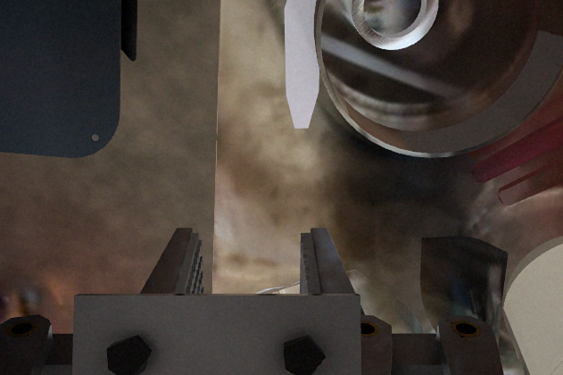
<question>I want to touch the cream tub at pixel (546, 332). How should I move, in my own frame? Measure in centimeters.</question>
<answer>right by 15.7 centimeters, down by 10.5 centimeters, forward by 12.9 centimeters</answer>
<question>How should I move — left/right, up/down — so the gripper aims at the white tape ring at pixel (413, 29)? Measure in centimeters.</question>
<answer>right by 8.0 centimeters, up by 5.2 centimeters</answer>
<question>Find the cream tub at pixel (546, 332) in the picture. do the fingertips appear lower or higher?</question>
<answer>higher</answer>
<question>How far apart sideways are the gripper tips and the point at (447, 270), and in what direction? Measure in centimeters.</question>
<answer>right by 12.0 centimeters</answer>
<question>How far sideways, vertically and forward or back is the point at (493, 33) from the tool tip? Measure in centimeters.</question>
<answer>right by 13.0 centimeters, up by 4.8 centimeters, forward by 19.0 centimeters</answer>
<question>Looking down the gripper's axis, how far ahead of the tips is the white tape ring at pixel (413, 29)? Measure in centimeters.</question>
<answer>16.7 centimeters</answer>
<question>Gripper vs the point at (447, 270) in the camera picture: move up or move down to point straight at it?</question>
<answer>down</answer>
